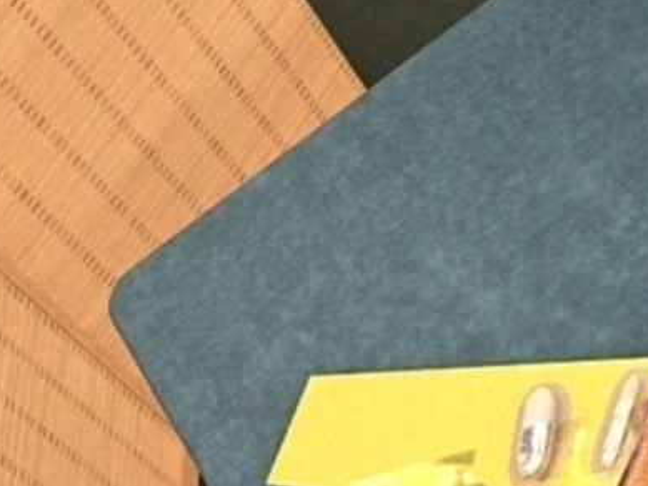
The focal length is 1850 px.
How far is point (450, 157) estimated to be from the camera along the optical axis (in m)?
1.199

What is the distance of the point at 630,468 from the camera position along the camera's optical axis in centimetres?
98.9

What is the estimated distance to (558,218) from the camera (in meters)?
1.127

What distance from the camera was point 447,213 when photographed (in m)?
1.172

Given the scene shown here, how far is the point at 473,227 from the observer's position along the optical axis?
3.788 feet

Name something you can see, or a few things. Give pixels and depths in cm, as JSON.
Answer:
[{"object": "yellow card", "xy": [455, 435], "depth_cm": 105.2}]

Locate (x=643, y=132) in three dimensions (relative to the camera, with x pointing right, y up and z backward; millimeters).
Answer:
(198, 69, -1136)

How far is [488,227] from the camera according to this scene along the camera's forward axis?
3.769 ft

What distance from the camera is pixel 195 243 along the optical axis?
1.261 meters

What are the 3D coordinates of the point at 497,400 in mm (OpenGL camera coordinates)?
(99, -90, -1053)

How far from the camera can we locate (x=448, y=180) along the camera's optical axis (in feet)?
3.897
